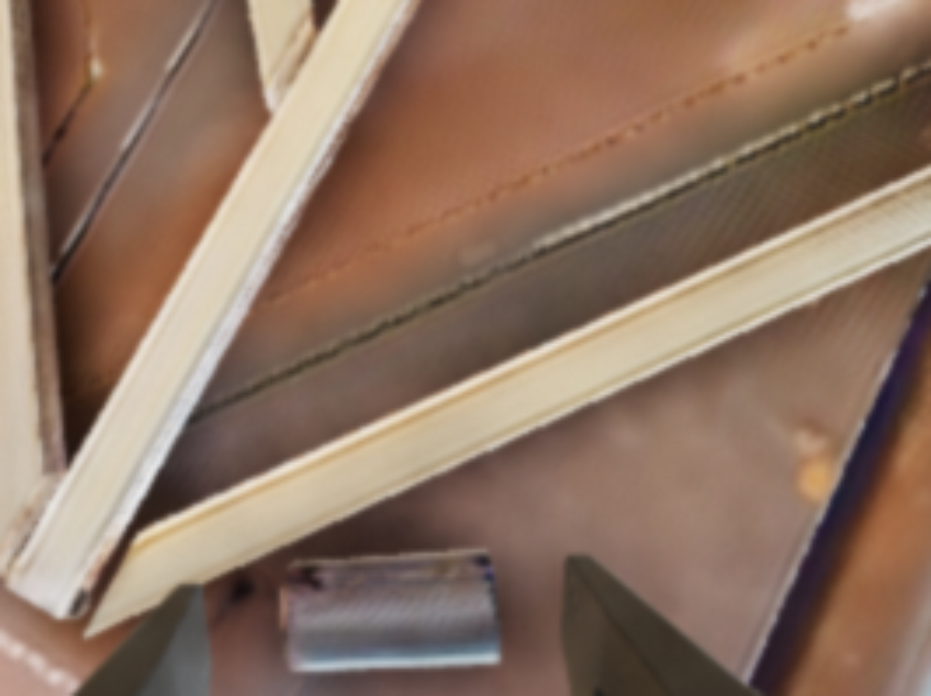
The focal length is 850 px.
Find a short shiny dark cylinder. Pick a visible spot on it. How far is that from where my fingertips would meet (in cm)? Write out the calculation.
Where the fingertips would meet: pixel (383, 607), depth ≈ 10.8 cm
Short shiny dark cylinder: pixel (425, 610), depth ≈ 13.6 cm
Ahead = object depth − fingertip depth = 13.6 − 10.8 = 2.8 cm
Right of the fingertips ≈ 0.8 cm
Down from the fingertips ≈ 1.3 cm
Total distance = √(ahead² + right² + down²) = √(2.8² + 0.8² + 1.3²) = 3.2 cm
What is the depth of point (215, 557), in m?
0.144
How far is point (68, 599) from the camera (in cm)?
14.3
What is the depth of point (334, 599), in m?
0.138
